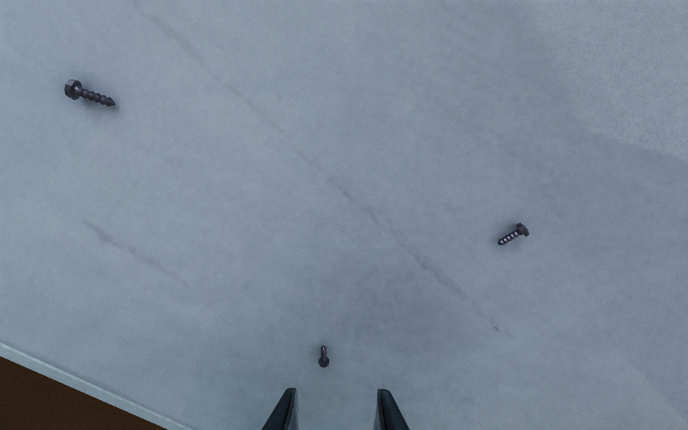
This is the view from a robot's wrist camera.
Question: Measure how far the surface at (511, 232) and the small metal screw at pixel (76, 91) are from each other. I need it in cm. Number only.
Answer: 11.9

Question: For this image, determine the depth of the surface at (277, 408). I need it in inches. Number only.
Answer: 3.4

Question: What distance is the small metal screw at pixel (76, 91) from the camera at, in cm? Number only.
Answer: 6.6

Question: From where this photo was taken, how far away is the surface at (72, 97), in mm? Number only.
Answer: 66

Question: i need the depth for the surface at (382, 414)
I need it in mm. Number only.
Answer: 84

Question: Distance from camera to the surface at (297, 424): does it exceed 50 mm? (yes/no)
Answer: yes

